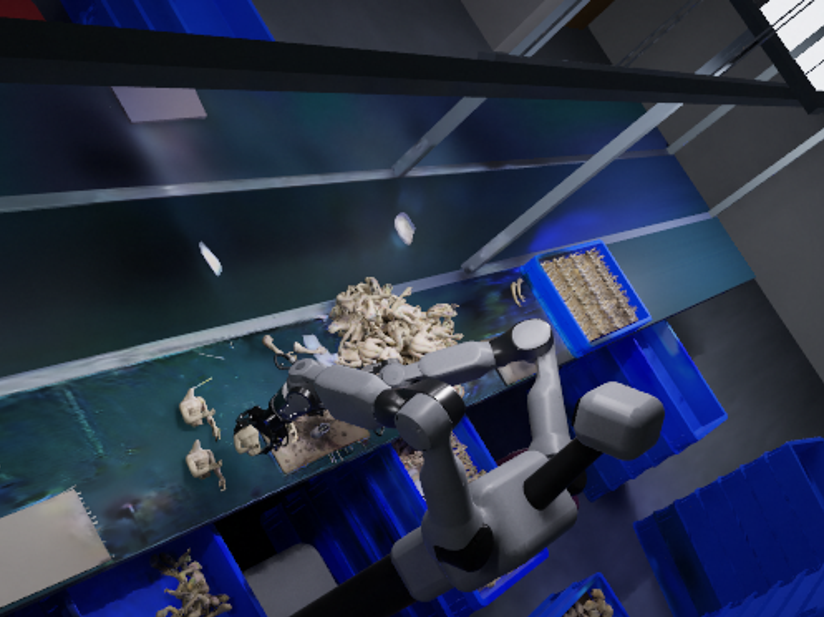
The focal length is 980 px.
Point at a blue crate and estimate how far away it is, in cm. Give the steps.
Pixel: (551, 307)
Endpoints: (558, 250), (615, 341)
Apparent span = sqrt((615 - 558)**2 + (341 - 250)**2) = 107 px
Actual span ~ 39.8 cm
Depth = focal length * actual span / apparent span = 980 * 39.8 / 107 = 364.5 cm
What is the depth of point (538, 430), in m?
2.317
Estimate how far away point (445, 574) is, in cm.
213.4
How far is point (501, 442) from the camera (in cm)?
412.3
